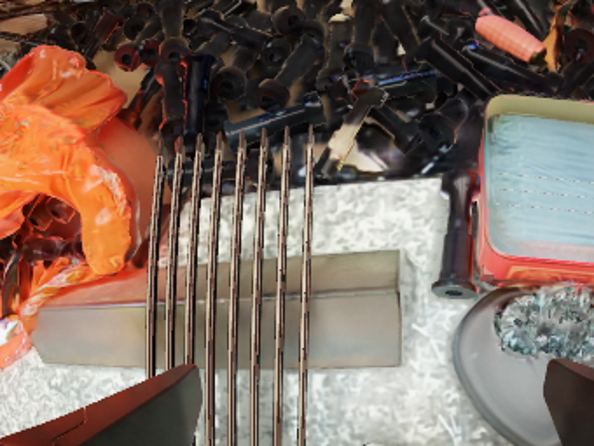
**Which is the far one, the black plastic tube near [175, 16] or the thin dark rod near [233, 396]?**
The black plastic tube, it's more distant.

**i need the depth for the grey metal bar near [353, 324]**
Approximately 23.0 centimeters.

**Is the spot at [441, 144] further away from the camera than the spot at [257, 291]? (Y/N)**
Y.

